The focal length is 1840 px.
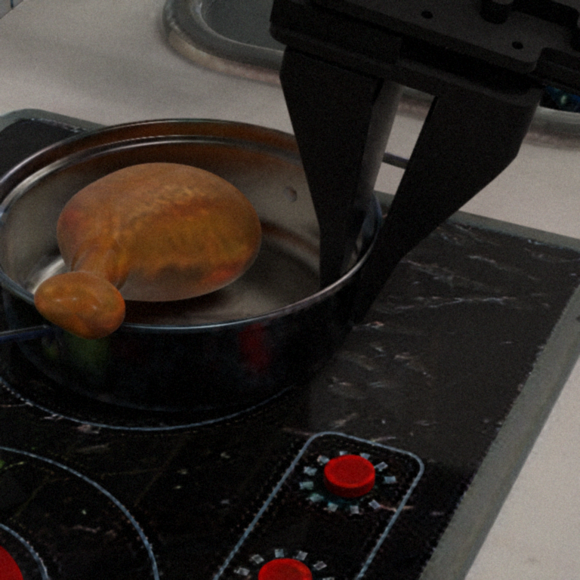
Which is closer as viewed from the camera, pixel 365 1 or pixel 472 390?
pixel 365 1

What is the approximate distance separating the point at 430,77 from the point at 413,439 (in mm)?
95

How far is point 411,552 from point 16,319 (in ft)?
0.374

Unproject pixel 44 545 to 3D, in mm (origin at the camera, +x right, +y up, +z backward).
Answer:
(-55, -57, -410)

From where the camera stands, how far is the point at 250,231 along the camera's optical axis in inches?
18.28

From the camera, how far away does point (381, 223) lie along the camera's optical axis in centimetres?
45.6

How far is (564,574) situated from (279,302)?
113mm

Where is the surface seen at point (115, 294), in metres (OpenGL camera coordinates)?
(-0.039, -0.001, -0.411)

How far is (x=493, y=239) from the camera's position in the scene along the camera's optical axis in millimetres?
510

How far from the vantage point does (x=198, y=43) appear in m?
0.599

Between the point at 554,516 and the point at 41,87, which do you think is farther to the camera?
the point at 41,87

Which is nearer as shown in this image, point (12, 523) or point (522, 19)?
point (522, 19)

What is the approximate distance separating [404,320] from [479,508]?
73 mm

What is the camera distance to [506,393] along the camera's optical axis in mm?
455

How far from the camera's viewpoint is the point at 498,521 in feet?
1.390

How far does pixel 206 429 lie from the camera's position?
443mm

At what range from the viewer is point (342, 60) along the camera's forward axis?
1.297 feet

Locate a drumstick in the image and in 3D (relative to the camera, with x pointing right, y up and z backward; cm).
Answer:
(170, 245), at (-2.9, 1.1, -44.4)
